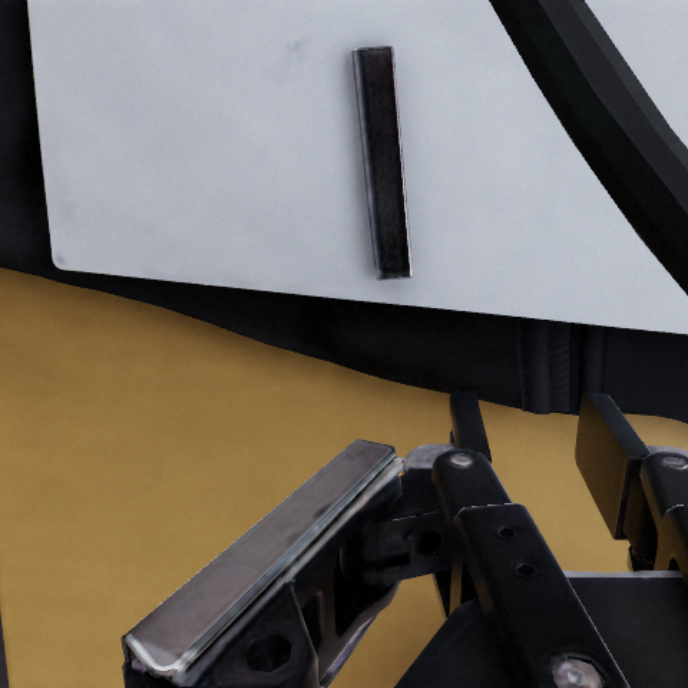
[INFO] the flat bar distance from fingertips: 0.09 meters
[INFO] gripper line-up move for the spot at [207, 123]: 0.08 meters left, 0.08 meters up
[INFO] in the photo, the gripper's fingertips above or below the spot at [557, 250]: below
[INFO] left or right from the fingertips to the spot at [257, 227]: left
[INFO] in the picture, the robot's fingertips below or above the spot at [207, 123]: below
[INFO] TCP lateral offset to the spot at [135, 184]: 0.11 meters left
